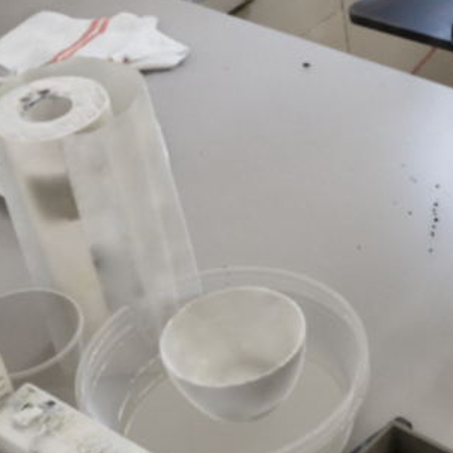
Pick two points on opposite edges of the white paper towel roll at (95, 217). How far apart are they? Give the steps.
Physical size ≈ 23.5 cm
Edge pixels: (51, 63), (121, 308)
Size in pixels = √((121 − 51)² + (308 − 63)²) = 255 px
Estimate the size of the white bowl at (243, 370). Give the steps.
Physical size ≈ 12.6 cm
Edge pixels: (161, 355), (304, 355)
Size in pixels = 304 − 161 = 143 px
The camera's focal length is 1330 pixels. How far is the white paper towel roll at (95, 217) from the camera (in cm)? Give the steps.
Distance = focal length × physical size ÷ size in pixels = 1330 × 23.5 ÷ 255 = 122.6 cm
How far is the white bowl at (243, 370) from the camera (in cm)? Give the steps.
Distance = focal length × physical size ÷ size in pixels = 1330 × 12.6 ÷ 143 = 117.2 cm
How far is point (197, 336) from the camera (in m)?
1.233
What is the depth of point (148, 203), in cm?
121.0
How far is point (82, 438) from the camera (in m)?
1.056
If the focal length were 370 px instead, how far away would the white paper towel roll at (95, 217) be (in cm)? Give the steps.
Distance = focal length × physical size ÷ size in pixels = 370 × 23.5 ÷ 255 = 34.1 cm
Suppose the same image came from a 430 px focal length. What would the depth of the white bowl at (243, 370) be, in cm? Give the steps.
Distance = focal length × physical size ÷ size in pixels = 430 × 12.6 ÷ 143 = 37.9 cm
